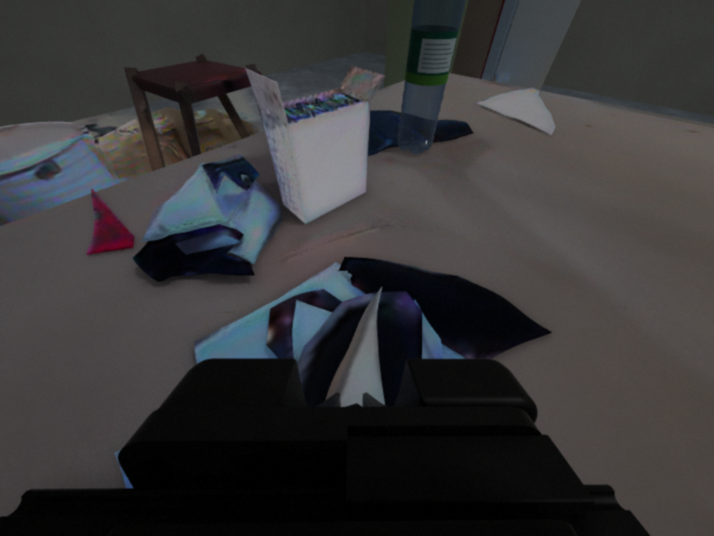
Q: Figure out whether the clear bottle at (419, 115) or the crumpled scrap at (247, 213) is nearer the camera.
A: the crumpled scrap
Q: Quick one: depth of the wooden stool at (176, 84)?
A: 33.7in
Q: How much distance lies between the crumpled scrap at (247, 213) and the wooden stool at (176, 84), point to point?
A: 36.4in
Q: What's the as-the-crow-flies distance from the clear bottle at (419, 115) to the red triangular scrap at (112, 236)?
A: 18.2in
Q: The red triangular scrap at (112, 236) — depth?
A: 12.1in
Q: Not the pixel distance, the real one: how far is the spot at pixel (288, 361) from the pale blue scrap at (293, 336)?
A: 6.4in
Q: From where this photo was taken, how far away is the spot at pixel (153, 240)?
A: 11.0in
